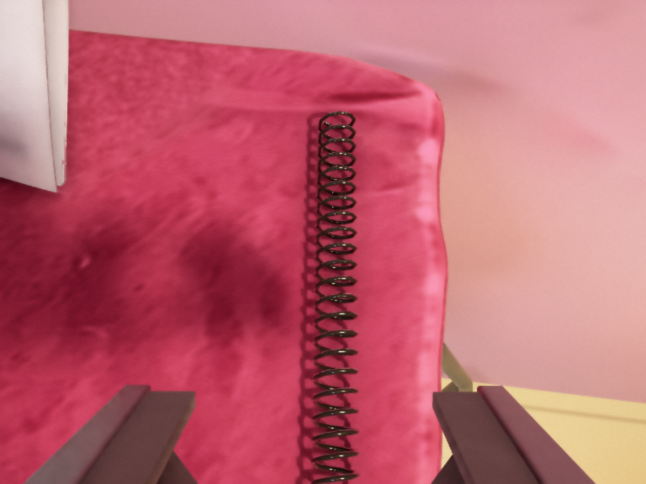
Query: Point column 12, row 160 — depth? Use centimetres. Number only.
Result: 20.4
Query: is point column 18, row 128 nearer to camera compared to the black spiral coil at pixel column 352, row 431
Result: no
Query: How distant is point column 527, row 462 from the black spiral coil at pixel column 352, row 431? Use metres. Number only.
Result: 0.100
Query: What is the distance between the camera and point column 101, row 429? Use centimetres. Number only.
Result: 7.7
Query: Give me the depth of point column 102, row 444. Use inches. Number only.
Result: 2.9
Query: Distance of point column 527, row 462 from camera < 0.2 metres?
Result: yes
